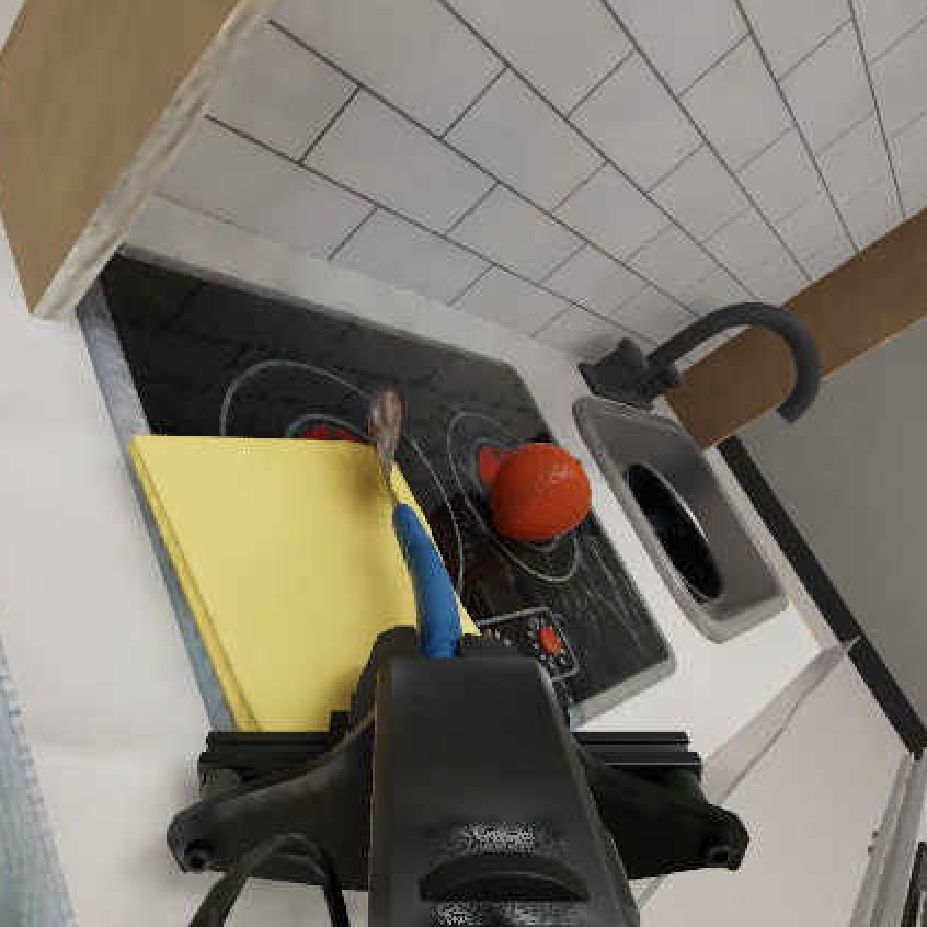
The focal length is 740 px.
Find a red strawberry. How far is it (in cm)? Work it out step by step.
Pixel: (540, 478)
Opposite edges: (490, 490), (591, 490)
Apparent span = 591 - 490 = 101 px
Actual span ≈ 4.0 cm
Depth = focal length * actual span / apparent span = 740 * 4.0 / 101 = 29.3 cm
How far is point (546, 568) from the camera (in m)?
0.324
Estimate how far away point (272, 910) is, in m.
0.158
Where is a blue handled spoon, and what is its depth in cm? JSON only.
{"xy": [445, 621], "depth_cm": 18.3}
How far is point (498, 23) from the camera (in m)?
0.263
